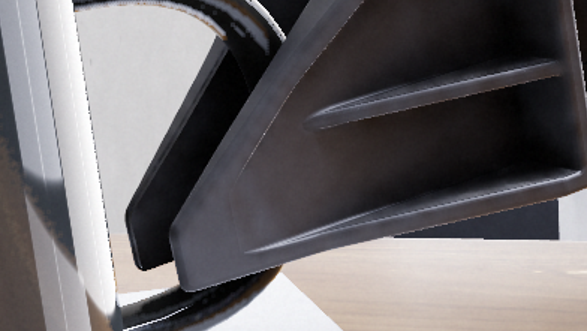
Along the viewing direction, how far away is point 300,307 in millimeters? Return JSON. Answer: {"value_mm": 403}
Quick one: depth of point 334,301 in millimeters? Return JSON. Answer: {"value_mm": 416}
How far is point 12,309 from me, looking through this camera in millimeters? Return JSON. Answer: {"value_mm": 235}
